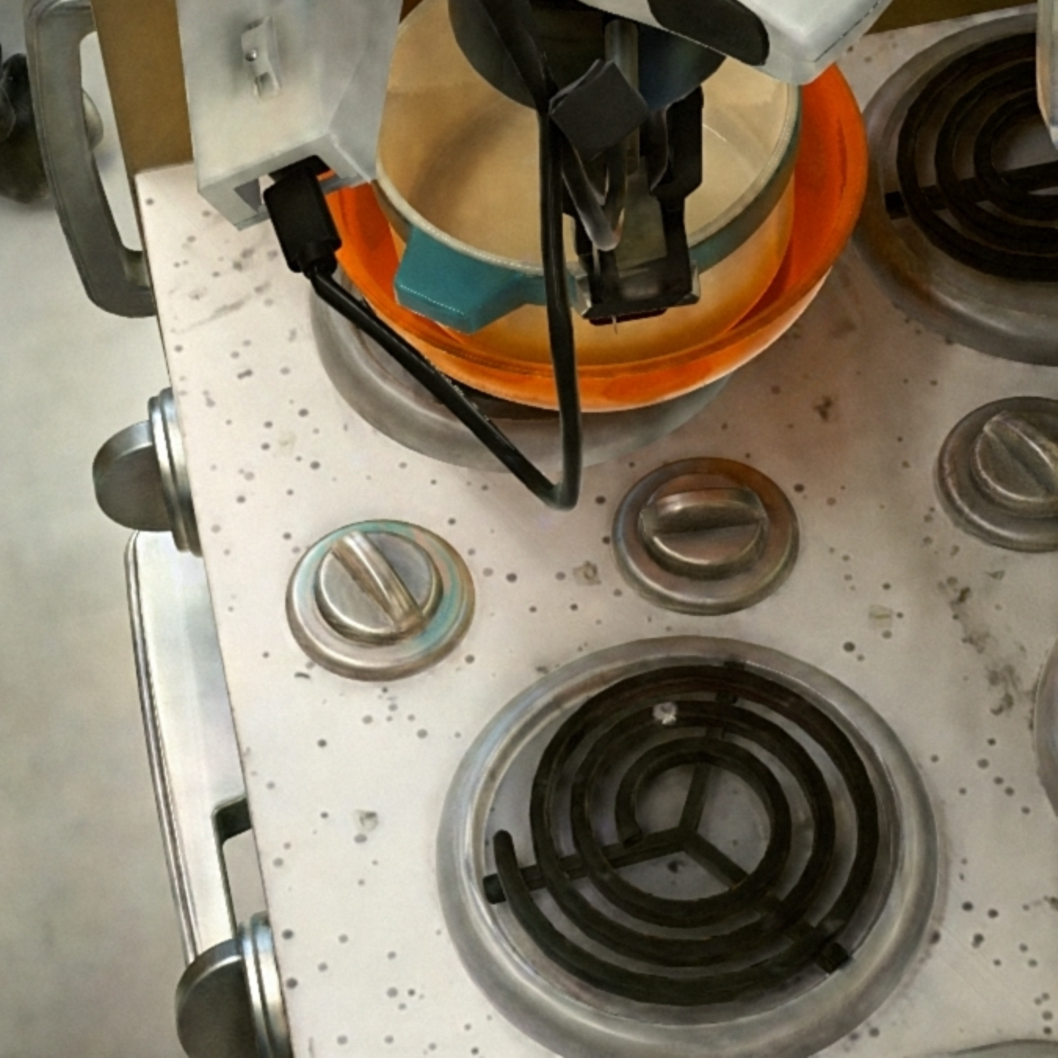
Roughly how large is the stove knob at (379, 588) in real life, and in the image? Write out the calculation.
Real size ≈ 3.7 cm
Edges: (315, 577), (443, 599)
Size in pixels = √((443 - 315)² + (599 - 577)²) = 130 px
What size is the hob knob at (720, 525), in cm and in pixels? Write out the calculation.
Real size ≈ 3.7 cm
Edges: (637, 525), (769, 525)
Size in pixels = 769 - 637 = 132 px
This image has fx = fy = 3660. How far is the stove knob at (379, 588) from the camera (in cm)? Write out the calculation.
Depth = focal length × real size / size in pixels = 3660 × 3.7 / 130 = 104.2 cm
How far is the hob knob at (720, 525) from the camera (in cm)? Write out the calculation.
Depth = focal length × real size / size in pixels = 3660 × 3.7 / 132 = 102.6 cm
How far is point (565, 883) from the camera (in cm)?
96.5
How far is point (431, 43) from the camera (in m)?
1.073
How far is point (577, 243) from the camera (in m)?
0.967
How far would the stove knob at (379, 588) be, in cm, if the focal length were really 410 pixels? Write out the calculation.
Depth = focal length × real size / size in pixels = 410 × 3.7 / 130 = 11.7 cm
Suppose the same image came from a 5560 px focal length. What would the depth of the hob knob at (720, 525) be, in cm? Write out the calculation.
Depth = focal length × real size / size in pixels = 5560 × 3.7 / 132 = 155.8 cm
